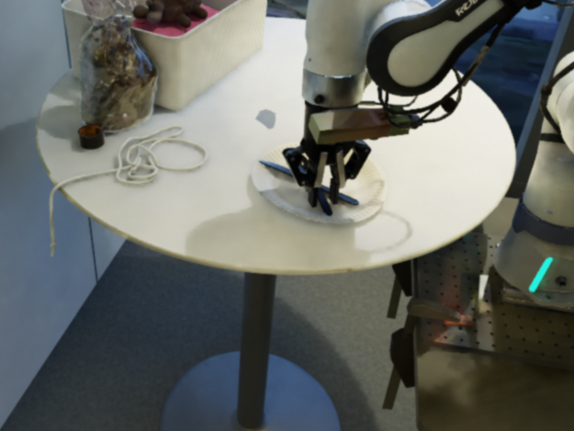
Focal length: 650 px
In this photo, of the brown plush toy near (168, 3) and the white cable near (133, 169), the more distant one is the brown plush toy.
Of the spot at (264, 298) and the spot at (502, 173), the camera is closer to the spot at (502, 173).
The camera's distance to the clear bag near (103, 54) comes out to 110.1 centimeters.
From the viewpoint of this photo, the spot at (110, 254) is 242.3 centimeters away.
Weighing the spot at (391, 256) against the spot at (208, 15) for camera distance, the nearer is the spot at (391, 256).
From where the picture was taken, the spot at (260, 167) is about 110.2 centimeters away.
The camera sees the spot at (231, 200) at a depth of 105.1 centimeters.
